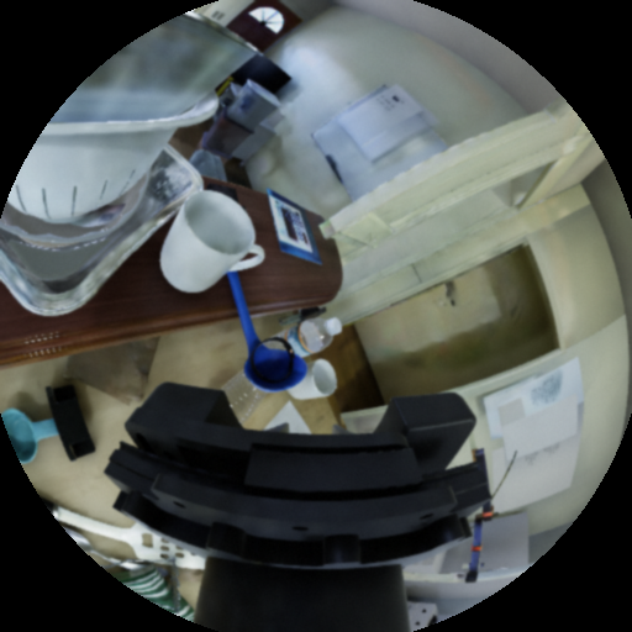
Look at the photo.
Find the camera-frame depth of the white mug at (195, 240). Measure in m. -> 0.163 metres.
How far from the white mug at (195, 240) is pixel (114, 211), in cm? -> 14.4 centimetres.
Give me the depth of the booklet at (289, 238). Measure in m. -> 0.448 metres.
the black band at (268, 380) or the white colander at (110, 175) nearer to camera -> The white colander.
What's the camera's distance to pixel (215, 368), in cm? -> 39.4 centimetres.
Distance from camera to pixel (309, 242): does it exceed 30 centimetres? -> Yes.
